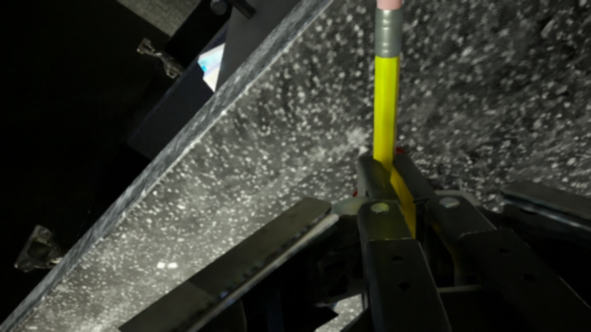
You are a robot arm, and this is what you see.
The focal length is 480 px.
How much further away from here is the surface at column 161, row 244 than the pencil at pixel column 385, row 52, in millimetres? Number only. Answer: 153
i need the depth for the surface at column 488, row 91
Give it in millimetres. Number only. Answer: 236
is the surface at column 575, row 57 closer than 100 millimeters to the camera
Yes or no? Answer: No.
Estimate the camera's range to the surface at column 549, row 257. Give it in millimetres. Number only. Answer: 122
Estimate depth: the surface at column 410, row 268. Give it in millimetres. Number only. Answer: 94
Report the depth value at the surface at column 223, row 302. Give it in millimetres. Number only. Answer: 93
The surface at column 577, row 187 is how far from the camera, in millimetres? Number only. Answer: 275
